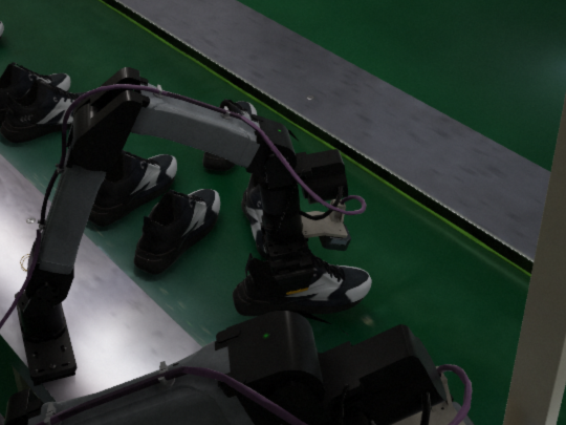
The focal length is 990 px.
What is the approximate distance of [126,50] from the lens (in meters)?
2.381

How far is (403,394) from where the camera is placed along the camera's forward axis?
0.791 m

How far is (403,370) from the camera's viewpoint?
785mm

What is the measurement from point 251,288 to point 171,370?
30.60 inches

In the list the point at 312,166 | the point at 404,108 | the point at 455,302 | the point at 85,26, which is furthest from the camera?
the point at 85,26

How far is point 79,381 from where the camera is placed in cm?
149.3

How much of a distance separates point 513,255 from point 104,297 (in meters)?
0.712

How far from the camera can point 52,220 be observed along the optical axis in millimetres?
1403

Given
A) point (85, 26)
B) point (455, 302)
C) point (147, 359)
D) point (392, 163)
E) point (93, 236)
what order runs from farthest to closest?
point (85, 26) > point (392, 163) > point (93, 236) > point (455, 302) > point (147, 359)

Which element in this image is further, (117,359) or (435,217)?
(435,217)

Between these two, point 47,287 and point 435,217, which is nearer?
point 47,287

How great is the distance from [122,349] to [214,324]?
0.163 m

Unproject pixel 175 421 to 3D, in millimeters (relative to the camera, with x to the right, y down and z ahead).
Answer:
(-84, 164, 778)

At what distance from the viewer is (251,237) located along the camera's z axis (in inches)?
71.10

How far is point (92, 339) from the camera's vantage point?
5.129 ft

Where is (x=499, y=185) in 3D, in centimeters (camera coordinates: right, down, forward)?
(41.4, -5.2, 189.1)

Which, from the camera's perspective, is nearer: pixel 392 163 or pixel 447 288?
pixel 447 288

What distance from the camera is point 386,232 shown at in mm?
1817

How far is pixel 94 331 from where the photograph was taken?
1.578 meters

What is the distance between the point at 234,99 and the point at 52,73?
1.460ft

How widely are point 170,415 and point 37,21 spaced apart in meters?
1.930

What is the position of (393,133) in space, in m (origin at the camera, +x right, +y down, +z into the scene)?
(0.229, -0.163, 2.036)

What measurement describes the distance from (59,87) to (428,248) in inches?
36.04
